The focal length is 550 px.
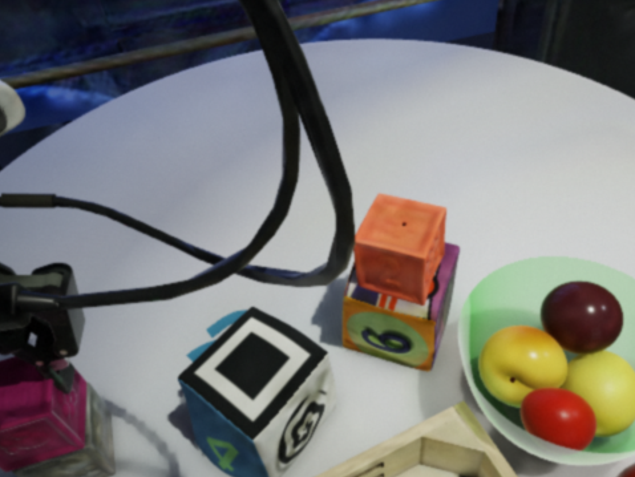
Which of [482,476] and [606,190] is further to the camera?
[606,190]

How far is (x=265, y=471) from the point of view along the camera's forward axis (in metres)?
0.384

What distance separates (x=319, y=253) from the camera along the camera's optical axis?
559mm

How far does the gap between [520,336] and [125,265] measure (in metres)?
0.393

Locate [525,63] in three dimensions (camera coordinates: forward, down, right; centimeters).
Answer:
(76.0, -24.3, 28.8)

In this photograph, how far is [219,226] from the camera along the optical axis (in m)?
0.601

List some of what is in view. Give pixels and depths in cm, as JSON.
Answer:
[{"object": "yellow fruit", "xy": [522, 352], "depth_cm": 38.5}, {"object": "grey block", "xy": [97, 457], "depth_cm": 39.9}, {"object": "dark red toy plum", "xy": [573, 327], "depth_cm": 38.4}, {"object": "large patterned toy cube", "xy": [278, 385], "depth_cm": 37.2}, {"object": "orange block", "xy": [400, 239], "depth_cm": 38.7}]

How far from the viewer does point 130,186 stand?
66.4 centimetres

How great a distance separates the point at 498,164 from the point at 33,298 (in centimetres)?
53.1

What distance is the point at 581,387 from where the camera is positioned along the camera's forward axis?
380 mm

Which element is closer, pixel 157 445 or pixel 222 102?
pixel 157 445

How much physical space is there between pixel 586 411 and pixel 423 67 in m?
0.557

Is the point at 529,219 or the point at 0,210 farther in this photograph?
the point at 0,210

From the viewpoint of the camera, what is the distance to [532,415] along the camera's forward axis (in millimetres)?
357

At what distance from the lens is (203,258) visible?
0.792 feet

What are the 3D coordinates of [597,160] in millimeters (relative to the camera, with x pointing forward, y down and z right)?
(611, -87, 311)

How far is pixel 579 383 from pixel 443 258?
13.0 cm

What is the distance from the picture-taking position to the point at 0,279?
308 mm
